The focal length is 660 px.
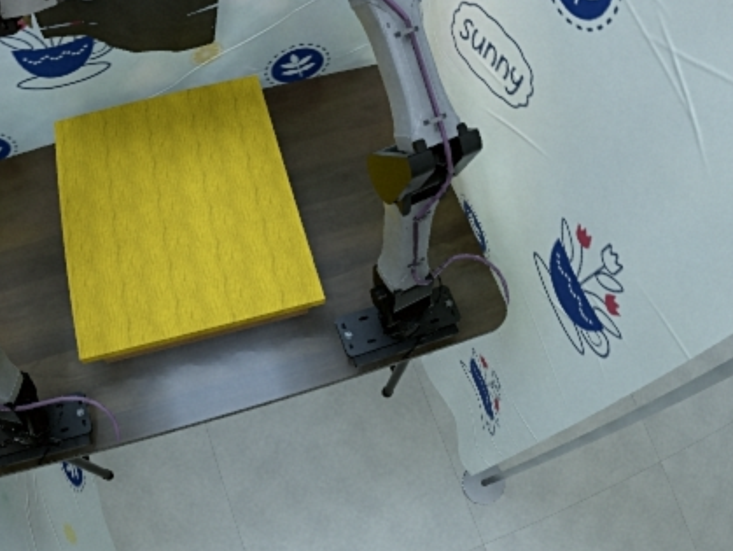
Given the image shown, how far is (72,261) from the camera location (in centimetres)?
99.2

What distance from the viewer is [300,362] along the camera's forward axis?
42.04 inches

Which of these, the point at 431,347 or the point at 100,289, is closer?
the point at 100,289

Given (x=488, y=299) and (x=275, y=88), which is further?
(x=275, y=88)

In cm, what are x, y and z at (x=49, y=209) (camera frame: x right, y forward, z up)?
(-58.9, 113.3, 12.0)

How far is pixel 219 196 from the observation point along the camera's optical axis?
1.064 m

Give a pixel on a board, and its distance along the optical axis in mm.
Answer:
(207, 209), 1053 mm

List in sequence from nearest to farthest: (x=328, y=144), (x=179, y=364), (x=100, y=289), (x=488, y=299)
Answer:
(x=100, y=289), (x=179, y=364), (x=488, y=299), (x=328, y=144)

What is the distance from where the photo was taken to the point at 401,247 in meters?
0.853

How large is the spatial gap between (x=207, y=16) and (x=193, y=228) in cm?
34.5

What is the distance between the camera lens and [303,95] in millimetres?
1286

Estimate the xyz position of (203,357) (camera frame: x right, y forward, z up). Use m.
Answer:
(-0.265, 1.054, -0.135)

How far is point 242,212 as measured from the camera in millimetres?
1056

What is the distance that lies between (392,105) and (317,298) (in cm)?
40.0

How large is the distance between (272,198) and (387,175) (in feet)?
1.268

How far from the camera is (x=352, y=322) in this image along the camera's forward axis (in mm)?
1065

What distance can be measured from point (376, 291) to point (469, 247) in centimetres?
28.8

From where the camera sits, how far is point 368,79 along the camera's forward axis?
1318mm
